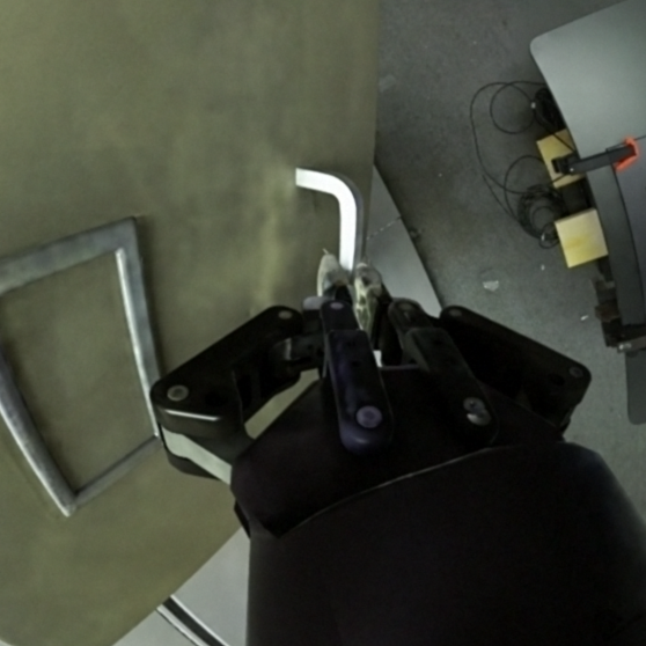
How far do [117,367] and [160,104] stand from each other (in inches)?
3.15

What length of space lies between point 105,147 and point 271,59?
0.256 feet

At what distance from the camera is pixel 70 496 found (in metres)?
0.095

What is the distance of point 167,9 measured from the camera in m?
0.071

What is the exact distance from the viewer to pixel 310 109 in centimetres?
15.0

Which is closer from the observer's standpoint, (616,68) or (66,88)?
(66,88)

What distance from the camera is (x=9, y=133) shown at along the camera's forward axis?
52 millimetres

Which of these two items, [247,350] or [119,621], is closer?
[247,350]

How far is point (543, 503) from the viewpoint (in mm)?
37

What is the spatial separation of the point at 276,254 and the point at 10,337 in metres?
0.115

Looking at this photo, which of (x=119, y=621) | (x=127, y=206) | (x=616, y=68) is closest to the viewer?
(x=127, y=206)

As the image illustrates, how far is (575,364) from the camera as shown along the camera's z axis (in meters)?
0.102

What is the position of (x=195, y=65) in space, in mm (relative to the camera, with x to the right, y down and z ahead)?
(-37, -77, 89)

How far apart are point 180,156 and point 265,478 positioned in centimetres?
9.1

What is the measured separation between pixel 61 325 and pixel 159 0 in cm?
9.4

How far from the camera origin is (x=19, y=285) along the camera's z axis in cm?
6.5

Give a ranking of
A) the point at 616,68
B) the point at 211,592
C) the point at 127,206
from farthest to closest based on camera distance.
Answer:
the point at 211,592 → the point at 616,68 → the point at 127,206

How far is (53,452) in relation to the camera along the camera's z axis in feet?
0.288

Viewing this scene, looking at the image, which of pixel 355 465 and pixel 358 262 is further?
pixel 358 262

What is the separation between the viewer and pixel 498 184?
105.4cm

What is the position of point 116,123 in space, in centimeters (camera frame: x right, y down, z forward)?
(-5.2, -5.0, 7.5)

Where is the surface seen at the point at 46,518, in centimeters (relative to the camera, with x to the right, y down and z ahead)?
(-8.8, 6.9, 8.9)

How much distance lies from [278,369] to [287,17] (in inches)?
5.42
